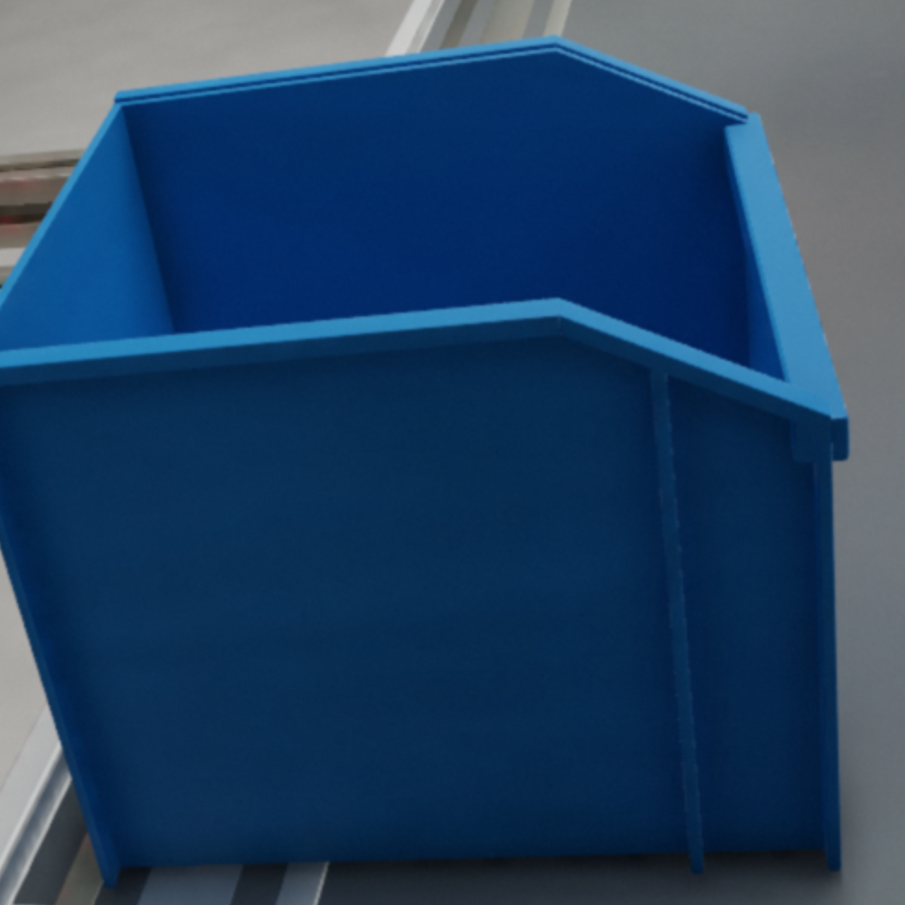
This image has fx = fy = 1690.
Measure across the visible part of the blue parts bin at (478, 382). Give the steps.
Physical size ≈ 18.4 cm
Edge pixels: (389, 55), (407, 860)
Size in the image = √((407 − 389)² + (860 − 55)²) = 805 px
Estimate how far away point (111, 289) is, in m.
0.395
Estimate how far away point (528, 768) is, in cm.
33.6
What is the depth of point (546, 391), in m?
0.292
